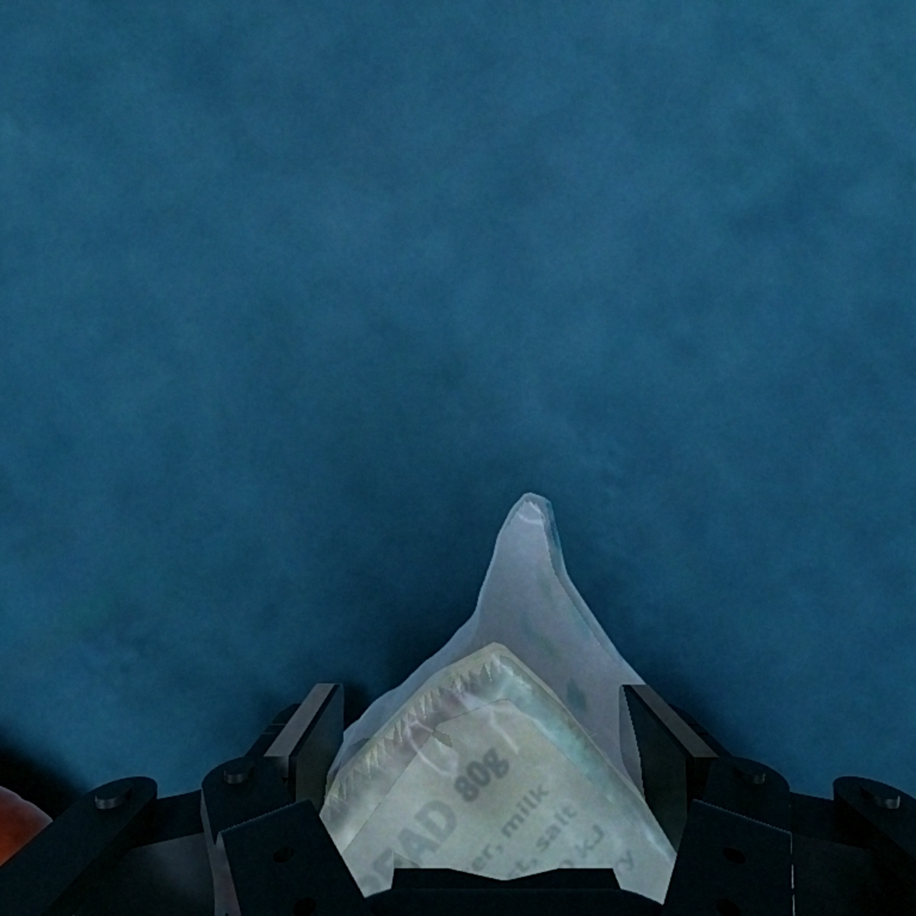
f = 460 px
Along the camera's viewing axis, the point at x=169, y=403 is 14.7 centimeters out.
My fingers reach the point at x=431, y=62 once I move 1.6 centimeters to the left, 20.8 centimeters up and 1.2 centimeters forward.
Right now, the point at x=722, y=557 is 8.9 centimeters from the gripper tips.
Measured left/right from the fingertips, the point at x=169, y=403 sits 9.9 centimeters to the left.
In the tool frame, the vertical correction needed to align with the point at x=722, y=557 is 4.2 centimeters up.
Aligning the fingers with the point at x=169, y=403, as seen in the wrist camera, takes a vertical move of 9.1 centimeters up.
